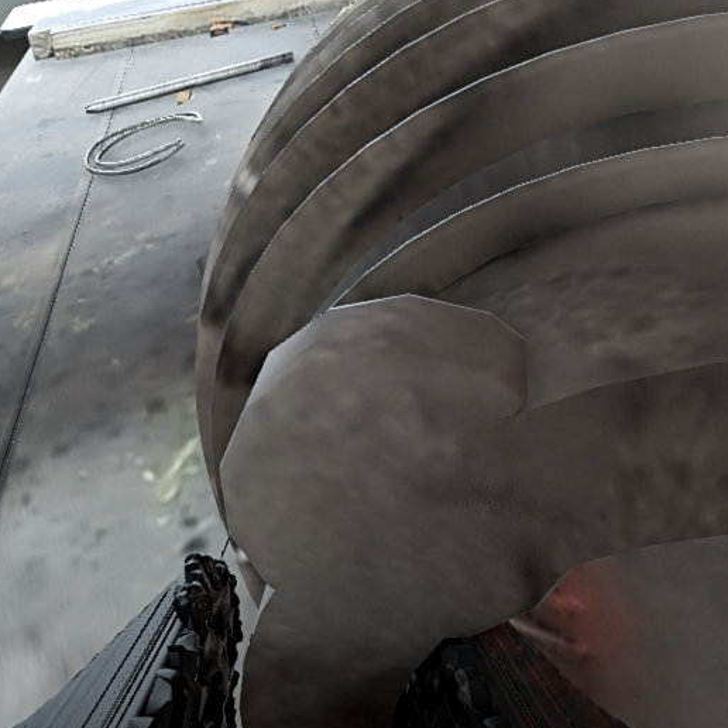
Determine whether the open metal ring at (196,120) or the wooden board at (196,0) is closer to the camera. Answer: the open metal ring
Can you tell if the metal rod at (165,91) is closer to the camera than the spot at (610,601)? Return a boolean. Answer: false
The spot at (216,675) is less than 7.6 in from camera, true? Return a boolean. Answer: true
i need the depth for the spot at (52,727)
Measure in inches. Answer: about 2.1 in
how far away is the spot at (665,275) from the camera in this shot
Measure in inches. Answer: about 2.5 in
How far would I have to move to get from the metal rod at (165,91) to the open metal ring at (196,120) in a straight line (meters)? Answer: about 0.090 m
